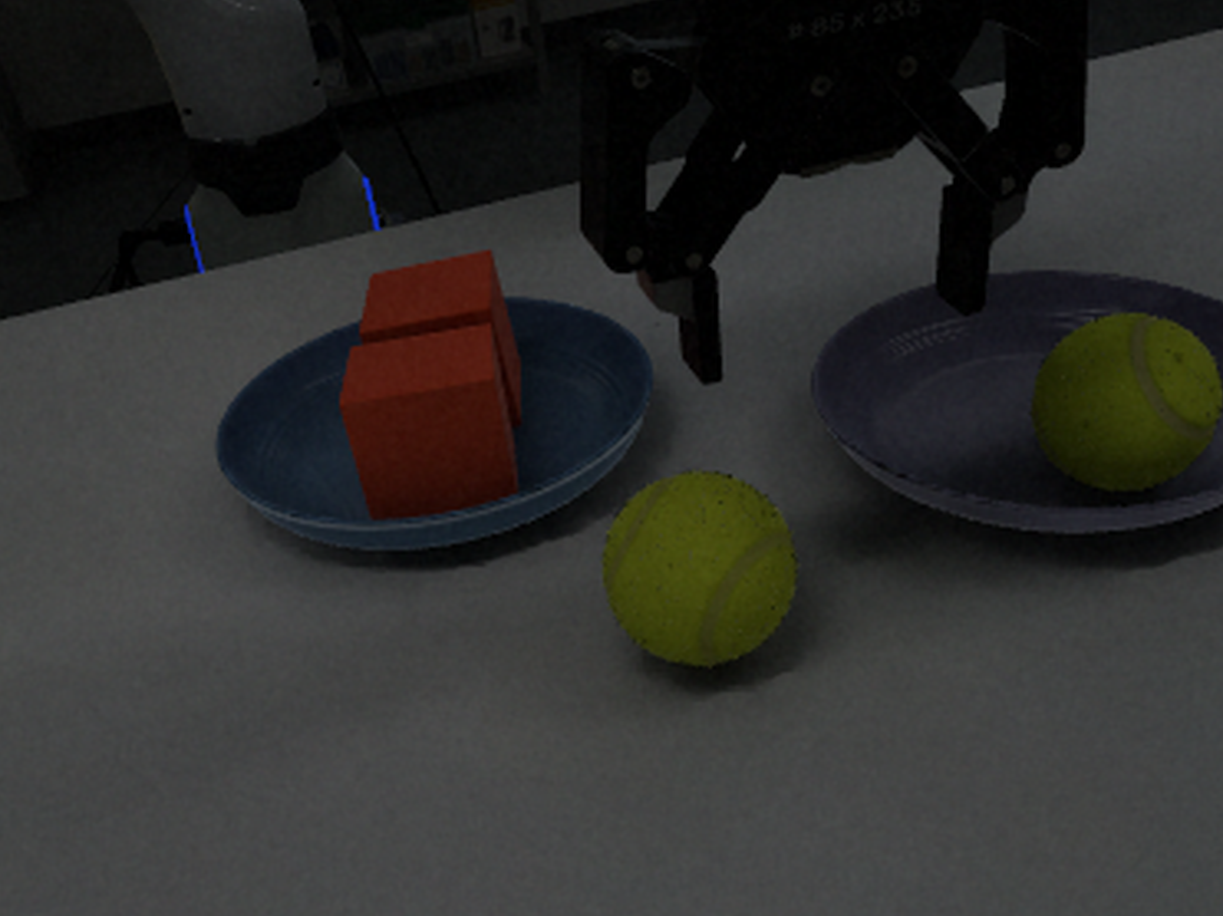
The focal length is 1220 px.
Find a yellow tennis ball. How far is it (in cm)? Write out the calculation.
Location: (726, 588)
Opposite edges: (603, 583), (797, 550)
Size in the image = √((797 − 603)² + (583 − 550)²) = 197 px
Physical size ≈ 6.6 cm
Distance = focal length × physical size / size in the image = 1220 × 6.6 / 197 = 40.9 cm
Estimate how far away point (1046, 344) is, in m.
0.572
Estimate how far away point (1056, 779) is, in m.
0.377
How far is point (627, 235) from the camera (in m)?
0.339
